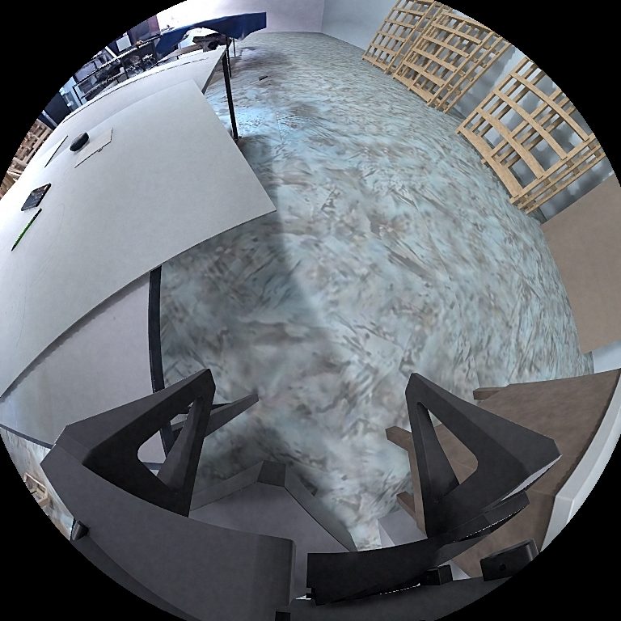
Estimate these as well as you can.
> From this vantage point, how far off is the large light grey sheet at 187,163? In m, please. Round it.
0.27
> does the spot at 251,512 exceed 0.24 meters in distance from the camera
Return a boolean.
True
> What depth would a depth sensor at the camera report for the spot at 192,218? In m, please. Round it.
0.24
> Find out if the spot at 96,376 is farther than 0.08 meters from the camera
Return a boolean.
True
> Distance of the spot at 175,148 from the lens? In m, please. Round it.
0.28
> Between the large light grey sheet at 187,163 and the spot at 96,376, how far is it? In m, please. Round it.
0.33
> Now determine: the spot at 284,475 or the spot at 107,200, which is farther from the camera?
spot at 284,475
> Estimate the real-world distance between the spot at 140,236 and the spot at 284,475. In m, please. Round it.
0.80
